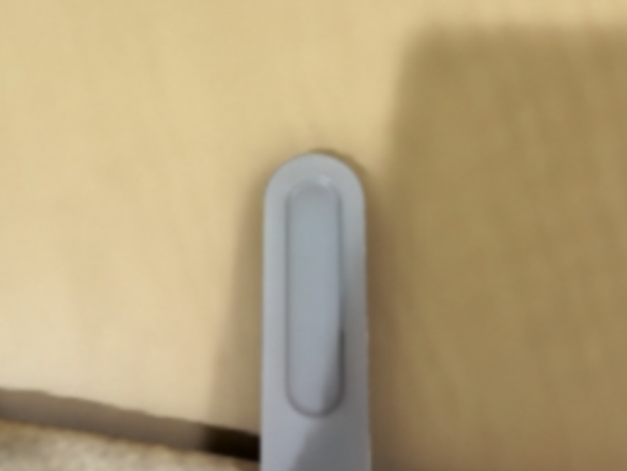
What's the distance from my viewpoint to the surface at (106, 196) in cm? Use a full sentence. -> In camera coordinates, the surface at (106, 196) has a depth of 18.4 centimetres.
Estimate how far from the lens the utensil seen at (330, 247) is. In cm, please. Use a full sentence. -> The utensil seen at (330, 247) sits 17.7 centimetres from the camera.
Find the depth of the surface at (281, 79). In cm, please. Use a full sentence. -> From where the picture was taken, the surface at (281, 79) is about 18.5 centimetres away.
